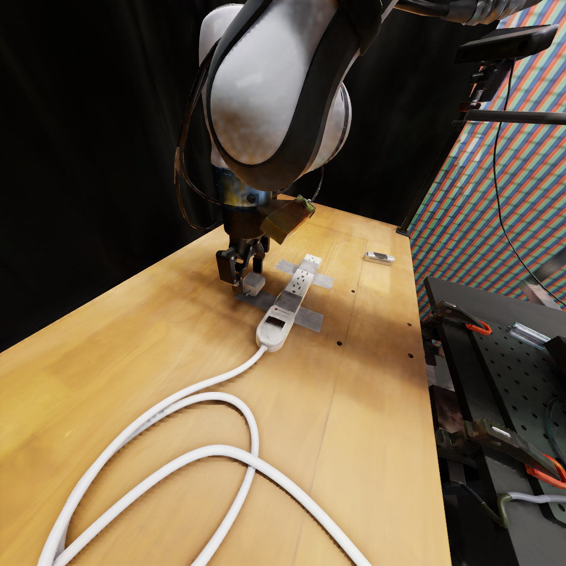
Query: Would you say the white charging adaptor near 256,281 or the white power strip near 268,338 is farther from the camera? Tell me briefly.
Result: I think the white charging adaptor.
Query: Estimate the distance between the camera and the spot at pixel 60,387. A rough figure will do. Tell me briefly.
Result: It's roughly 10 inches from the lens.
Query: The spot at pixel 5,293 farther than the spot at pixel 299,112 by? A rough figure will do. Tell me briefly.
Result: By about 7 inches.
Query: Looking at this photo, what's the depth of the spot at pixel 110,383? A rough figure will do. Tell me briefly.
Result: Looks like 11 inches.
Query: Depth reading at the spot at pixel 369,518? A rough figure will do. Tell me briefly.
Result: 8 inches or so.
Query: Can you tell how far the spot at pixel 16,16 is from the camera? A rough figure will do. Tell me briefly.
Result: Its depth is about 9 inches.
